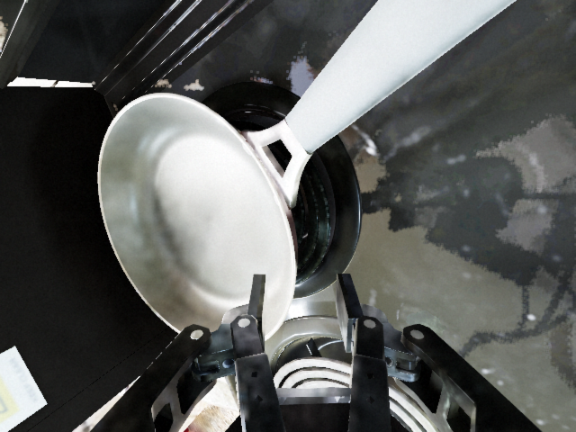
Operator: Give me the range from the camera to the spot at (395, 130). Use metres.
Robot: 0.188m
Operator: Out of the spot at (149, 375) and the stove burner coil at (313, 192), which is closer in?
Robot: the spot at (149, 375)
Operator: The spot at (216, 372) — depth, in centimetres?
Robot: 12.7cm
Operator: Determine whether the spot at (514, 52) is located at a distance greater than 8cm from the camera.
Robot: yep
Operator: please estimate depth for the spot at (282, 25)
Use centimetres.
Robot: 20.4cm
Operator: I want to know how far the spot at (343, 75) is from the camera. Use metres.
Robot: 0.119m
